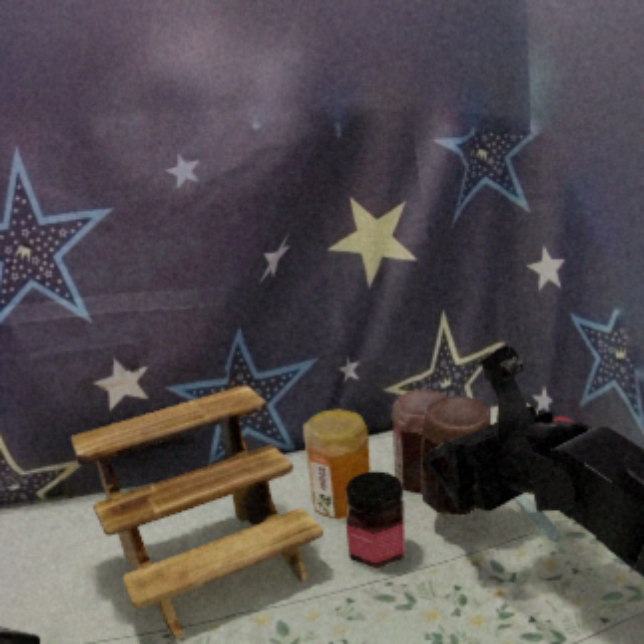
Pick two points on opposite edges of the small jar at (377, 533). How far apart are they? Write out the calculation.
Actual size ≈ 5.8 cm
Endpoints: (346, 533), (404, 533)
Apparent size = 404 − 346 = 58 px
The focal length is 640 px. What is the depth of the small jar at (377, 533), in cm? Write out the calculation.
Distance = focal length × actual size / apparent size = 640 × 5.8 / 58 = 64.0 cm
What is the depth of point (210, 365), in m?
0.785
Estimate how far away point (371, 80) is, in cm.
72.8
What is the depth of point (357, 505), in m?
0.603
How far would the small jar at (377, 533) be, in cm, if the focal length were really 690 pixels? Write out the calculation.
Distance = focal length × actual size / apparent size = 690 × 5.8 / 58 = 69.0 cm
